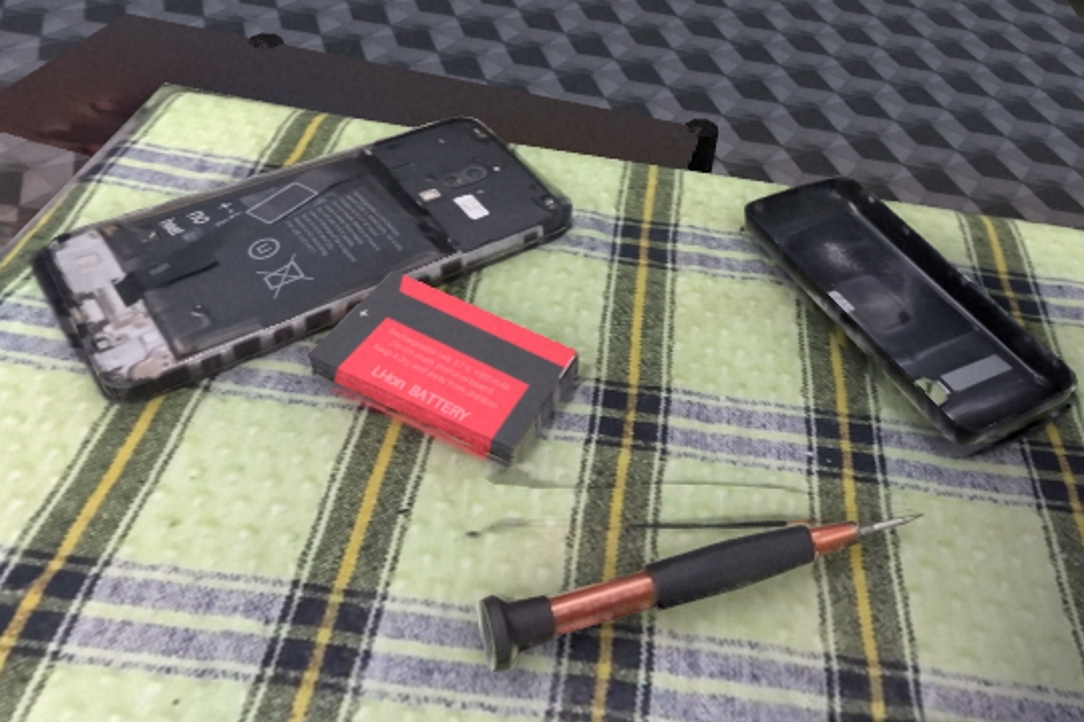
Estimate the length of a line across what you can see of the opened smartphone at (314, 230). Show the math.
Physical size ≈ 16.4 cm
Opposite edges: (76, 326), (515, 150)
Size in the image = √((515 - 76)² + (326 - 150)²) = 473 px
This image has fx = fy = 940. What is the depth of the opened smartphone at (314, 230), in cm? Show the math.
Depth = focal length · physical size / size in the image = 940 · 16.4 / 473 = 32.6 cm
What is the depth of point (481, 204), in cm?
34.7
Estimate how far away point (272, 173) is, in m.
0.344
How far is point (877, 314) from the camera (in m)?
0.334
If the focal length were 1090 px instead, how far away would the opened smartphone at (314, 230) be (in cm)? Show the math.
Depth = focal length · physical size / size in the image = 1090 · 16.4 / 473 = 37.8 cm
